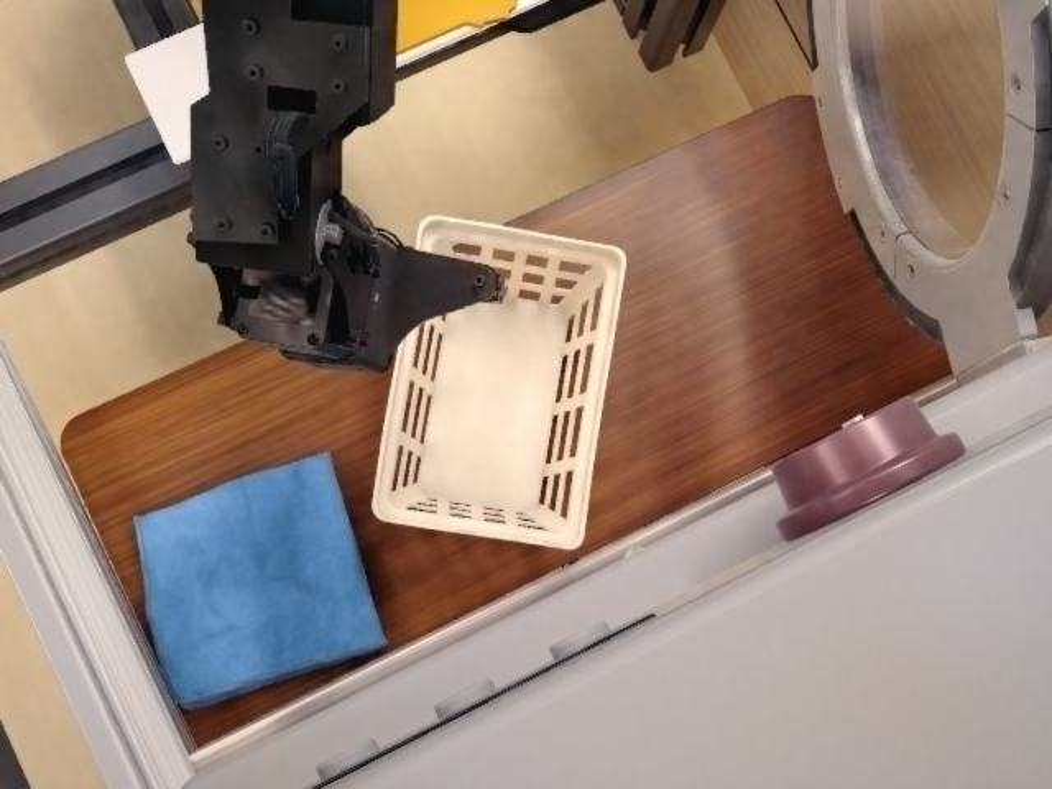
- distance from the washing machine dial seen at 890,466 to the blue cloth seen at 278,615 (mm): 472
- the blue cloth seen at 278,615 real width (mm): 105
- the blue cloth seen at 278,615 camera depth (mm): 794
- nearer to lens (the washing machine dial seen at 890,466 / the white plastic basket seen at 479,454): washing machine dial
